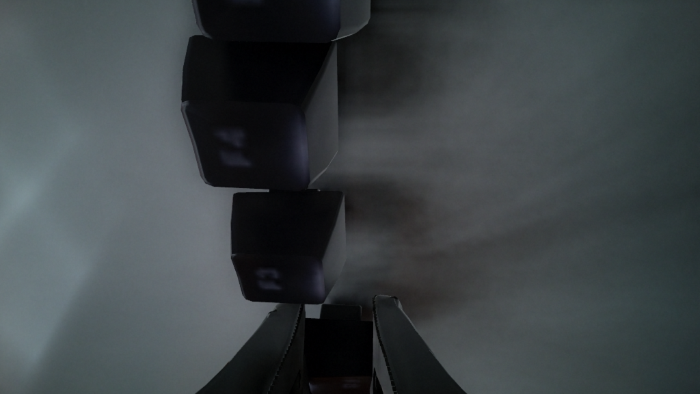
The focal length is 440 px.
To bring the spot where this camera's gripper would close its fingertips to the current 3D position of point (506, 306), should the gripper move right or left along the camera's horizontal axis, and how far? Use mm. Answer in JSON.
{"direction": "right", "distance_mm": 38}

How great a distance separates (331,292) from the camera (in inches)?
3.81

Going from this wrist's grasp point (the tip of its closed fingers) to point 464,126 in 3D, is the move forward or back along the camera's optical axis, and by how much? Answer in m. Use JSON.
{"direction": "back", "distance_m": 0.025}

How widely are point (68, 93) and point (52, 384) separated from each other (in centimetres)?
10.4

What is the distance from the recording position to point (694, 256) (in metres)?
0.089

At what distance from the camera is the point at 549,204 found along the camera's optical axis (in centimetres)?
7.9

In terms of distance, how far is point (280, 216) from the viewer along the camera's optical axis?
65 millimetres

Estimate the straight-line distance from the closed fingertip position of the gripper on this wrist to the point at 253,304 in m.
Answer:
0.021

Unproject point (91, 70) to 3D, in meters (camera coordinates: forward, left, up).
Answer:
(0.061, 0.036, 0.017)

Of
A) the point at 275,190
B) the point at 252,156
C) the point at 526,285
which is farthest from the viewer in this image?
the point at 526,285

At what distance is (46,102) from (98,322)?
61mm

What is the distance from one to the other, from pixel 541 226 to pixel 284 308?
0.051 m

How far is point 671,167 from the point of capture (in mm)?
73

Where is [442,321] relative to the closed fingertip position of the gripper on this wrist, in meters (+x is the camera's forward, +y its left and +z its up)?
(0.012, -0.024, -0.004)

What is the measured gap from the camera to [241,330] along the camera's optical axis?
107 millimetres

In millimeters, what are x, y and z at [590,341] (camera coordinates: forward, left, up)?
(112, -62, -37)

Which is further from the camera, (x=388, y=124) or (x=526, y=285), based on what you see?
(x=526, y=285)

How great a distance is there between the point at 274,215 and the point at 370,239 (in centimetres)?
2.5

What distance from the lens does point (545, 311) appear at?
0.103 meters

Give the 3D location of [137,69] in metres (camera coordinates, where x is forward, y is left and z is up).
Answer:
(0.061, 0.029, 0.018)

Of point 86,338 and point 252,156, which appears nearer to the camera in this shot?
point 252,156

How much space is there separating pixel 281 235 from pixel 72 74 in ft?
0.120

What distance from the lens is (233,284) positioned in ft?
0.310

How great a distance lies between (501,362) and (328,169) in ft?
0.268

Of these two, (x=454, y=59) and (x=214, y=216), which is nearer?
(x=454, y=59)

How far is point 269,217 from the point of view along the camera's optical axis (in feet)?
0.214

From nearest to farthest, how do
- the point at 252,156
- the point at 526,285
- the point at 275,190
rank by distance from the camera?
the point at 252,156, the point at 275,190, the point at 526,285
